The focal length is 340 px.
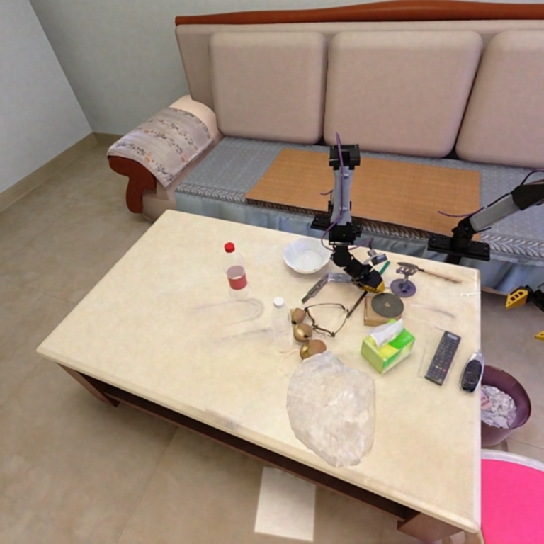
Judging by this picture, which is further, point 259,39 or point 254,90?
point 254,90

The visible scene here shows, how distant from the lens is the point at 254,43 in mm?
1801

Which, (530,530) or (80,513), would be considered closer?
(530,530)

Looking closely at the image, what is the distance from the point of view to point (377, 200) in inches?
63.06

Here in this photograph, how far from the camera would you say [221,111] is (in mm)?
2089

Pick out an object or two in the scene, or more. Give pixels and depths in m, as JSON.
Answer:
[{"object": "dark grey grinding disc", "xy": [389, 310], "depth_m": 1.066}, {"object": "translucent plastic bag", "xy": [329, 416], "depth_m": 0.845}, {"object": "clear bottle", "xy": [234, 270], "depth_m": 1.069}, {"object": "empty water bottle", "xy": [284, 341], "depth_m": 1.013}, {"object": "black remote", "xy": [445, 361], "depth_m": 0.958}, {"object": "green tissue pack", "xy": [380, 349], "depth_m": 0.931}]

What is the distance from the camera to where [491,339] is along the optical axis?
1499 millimetres

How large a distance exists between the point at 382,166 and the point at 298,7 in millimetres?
1012

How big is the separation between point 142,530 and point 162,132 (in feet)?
6.17

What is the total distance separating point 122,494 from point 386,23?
89.96 inches

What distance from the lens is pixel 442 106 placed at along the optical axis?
64.51 inches

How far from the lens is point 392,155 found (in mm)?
1877

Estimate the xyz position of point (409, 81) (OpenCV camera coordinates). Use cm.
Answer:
(65.4, -91.1, 163.1)

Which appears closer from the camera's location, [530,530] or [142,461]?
[530,530]

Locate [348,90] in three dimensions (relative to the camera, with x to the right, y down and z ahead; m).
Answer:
(0.394, -0.932, 1.753)

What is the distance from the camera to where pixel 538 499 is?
88.9cm

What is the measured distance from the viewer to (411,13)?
156.7 centimetres

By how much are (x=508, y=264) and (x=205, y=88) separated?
1966 mm
